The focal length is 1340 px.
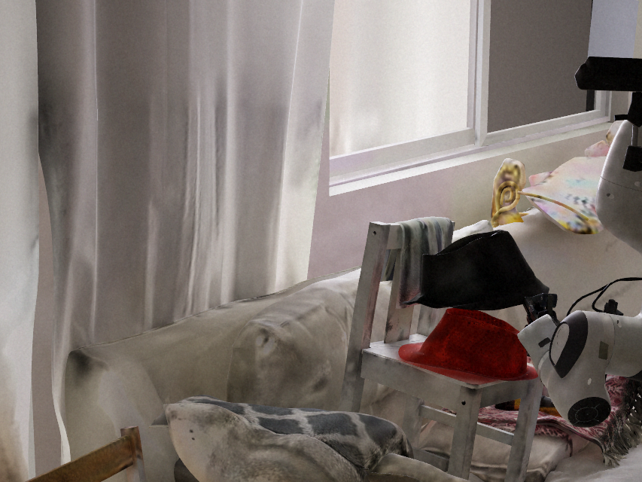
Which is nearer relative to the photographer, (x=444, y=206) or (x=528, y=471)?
(x=528, y=471)

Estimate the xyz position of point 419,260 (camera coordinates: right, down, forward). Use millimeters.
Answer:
(190, 37, 2568)

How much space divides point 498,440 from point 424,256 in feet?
1.445

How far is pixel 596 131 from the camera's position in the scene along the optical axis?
4.094 metres

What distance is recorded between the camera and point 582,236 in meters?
3.495

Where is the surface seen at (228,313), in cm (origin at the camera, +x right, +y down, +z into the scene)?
(-19.0, 14.9, 274.1)

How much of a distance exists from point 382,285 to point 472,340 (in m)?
0.431

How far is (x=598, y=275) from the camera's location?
3.511 m

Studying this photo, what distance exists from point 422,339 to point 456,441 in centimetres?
32.2

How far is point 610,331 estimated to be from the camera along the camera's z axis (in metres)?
2.084

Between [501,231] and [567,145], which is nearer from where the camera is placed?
[501,231]

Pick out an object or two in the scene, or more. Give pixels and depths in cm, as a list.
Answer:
- red hat (477,349): 242.7 cm
- black hat (497,279): 239.1 cm

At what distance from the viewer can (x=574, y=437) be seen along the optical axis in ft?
8.800

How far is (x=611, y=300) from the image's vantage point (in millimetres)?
2227

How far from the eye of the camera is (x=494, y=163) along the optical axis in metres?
3.653

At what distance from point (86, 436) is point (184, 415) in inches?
11.08

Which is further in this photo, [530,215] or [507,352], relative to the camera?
[530,215]

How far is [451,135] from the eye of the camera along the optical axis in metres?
3.645
